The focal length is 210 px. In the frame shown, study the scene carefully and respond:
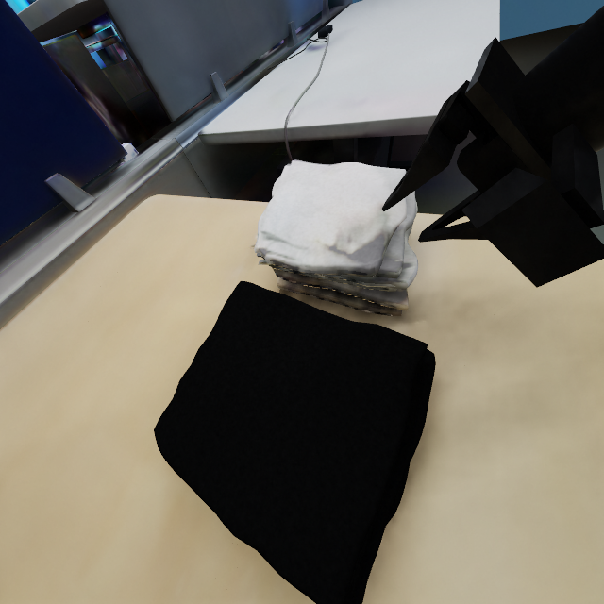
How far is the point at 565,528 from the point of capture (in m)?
0.148

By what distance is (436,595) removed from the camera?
145 millimetres

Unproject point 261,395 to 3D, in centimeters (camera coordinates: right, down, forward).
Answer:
(-3.0, 7.0, 15.3)

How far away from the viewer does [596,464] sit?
16.0 cm

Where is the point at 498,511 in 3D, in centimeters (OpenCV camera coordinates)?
(15.2, 16.1, 15.8)

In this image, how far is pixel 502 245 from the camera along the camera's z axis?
0.086 metres

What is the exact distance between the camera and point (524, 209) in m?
0.077

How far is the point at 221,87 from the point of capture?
0.733 m

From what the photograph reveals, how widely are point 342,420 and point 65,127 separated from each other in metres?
0.779

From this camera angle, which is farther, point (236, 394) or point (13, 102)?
point (13, 102)

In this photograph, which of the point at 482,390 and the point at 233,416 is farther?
the point at 482,390

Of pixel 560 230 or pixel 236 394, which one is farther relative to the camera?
pixel 236 394

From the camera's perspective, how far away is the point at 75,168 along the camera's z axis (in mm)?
478

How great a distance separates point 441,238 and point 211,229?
1.373 ft

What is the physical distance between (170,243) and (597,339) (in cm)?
64.5

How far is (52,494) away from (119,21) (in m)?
0.931

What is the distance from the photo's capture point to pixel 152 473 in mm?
224
